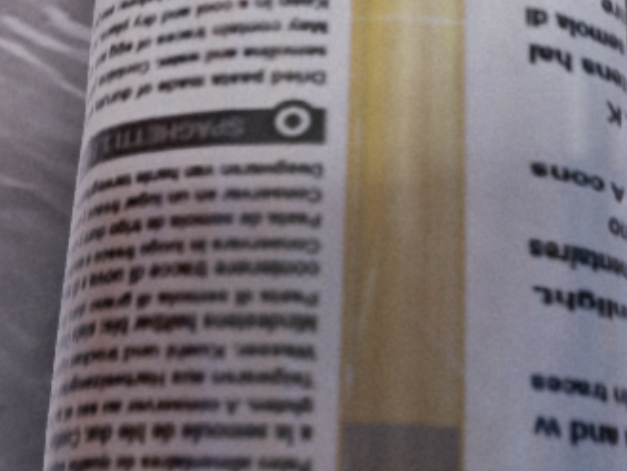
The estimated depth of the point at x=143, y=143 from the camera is 5 inches.
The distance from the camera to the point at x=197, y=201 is 5 inches.
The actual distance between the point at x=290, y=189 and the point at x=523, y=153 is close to 1 inch.
